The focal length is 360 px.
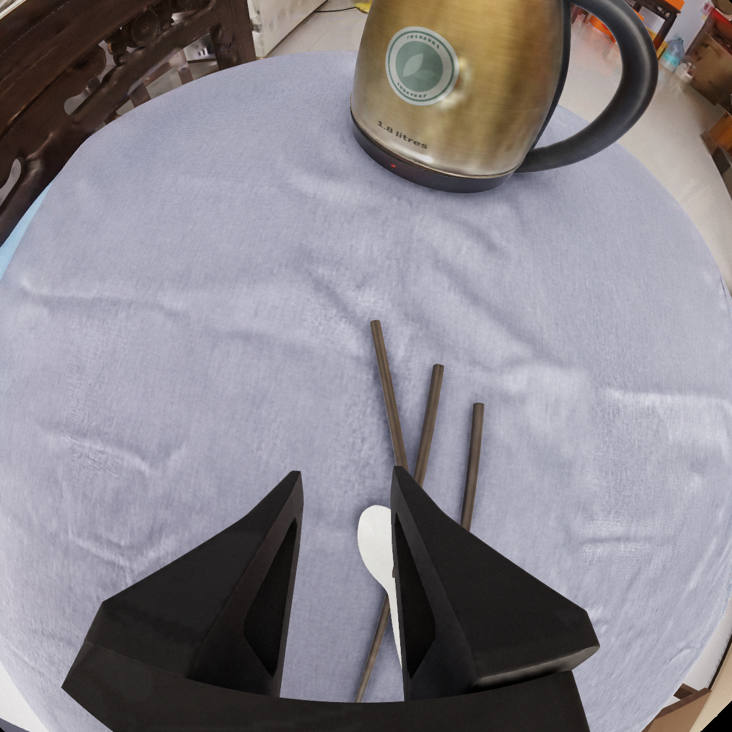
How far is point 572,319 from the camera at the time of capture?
9.29 inches

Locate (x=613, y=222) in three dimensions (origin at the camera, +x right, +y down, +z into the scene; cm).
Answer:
(24.4, -13.7, 26.8)

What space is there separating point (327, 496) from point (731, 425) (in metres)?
0.404

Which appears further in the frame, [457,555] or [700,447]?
[700,447]

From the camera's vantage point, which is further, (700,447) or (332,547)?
(700,447)

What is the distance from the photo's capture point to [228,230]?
0.774 ft

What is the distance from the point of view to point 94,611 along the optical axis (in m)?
0.159

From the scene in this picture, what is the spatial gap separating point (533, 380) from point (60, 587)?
38.2cm

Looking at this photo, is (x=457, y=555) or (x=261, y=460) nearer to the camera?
(x=457, y=555)

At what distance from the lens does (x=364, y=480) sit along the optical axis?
20.0cm

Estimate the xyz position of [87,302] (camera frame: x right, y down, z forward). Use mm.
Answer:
(-217, -48, 214)

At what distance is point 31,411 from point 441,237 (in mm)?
350

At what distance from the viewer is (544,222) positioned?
257mm

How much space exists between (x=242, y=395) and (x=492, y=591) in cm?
19.0

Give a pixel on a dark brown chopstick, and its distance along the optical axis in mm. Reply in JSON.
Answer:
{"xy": [376, 336], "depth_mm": 215}

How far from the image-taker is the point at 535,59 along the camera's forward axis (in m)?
0.136

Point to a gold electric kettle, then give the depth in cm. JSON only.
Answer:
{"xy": [468, 123], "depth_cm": 18.4}

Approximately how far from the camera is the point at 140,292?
0.220 m

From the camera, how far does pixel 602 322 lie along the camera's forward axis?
9.36 inches
